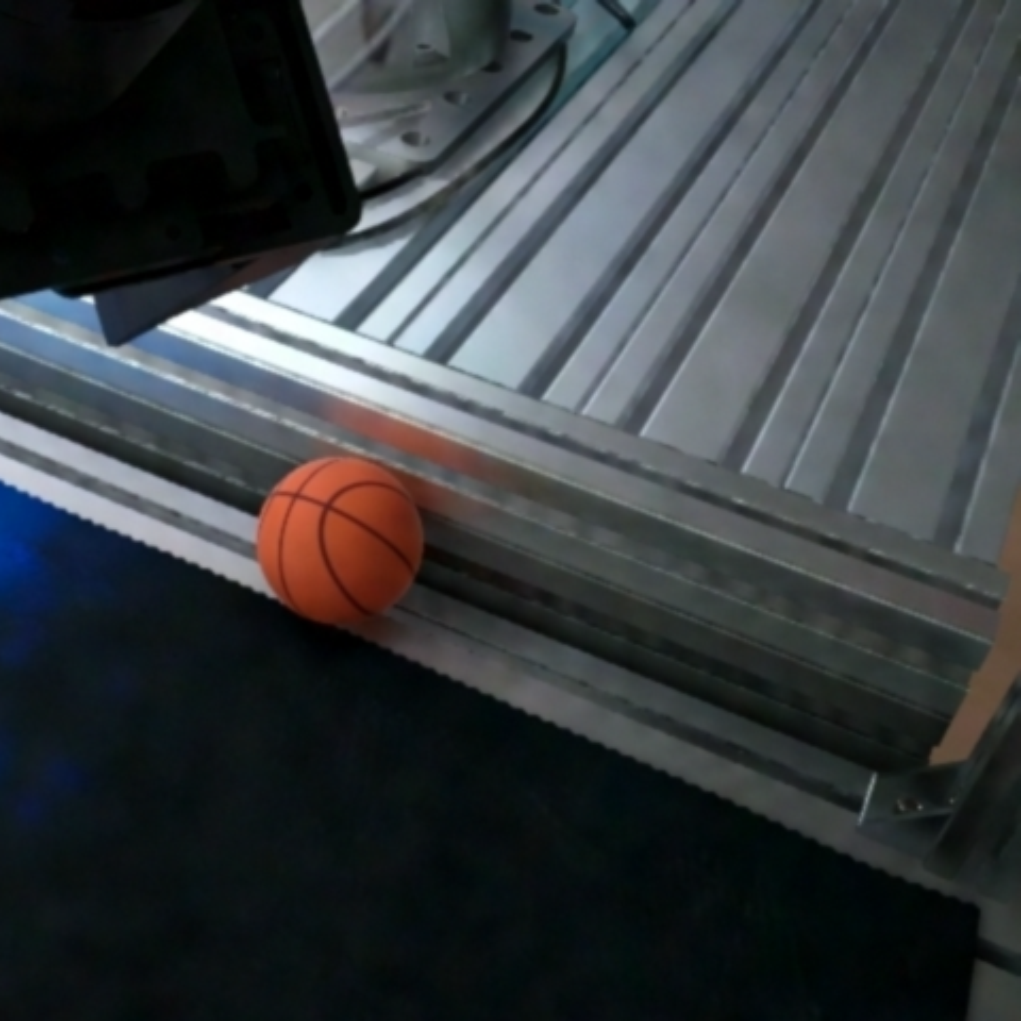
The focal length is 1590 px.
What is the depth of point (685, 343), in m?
0.673
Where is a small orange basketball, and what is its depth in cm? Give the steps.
Position in the image: (328, 528)
Endpoints: (280, 482), (397, 599)
Size in the image = √((397 - 280)² + (599 - 482)²) = 165 px
Real size ≈ 6.1 cm
Depth = focal length · real size / size in the image = 1590 · 6.1 / 165 = 58.8 cm
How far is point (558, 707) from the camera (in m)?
0.592
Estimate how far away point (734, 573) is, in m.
0.566
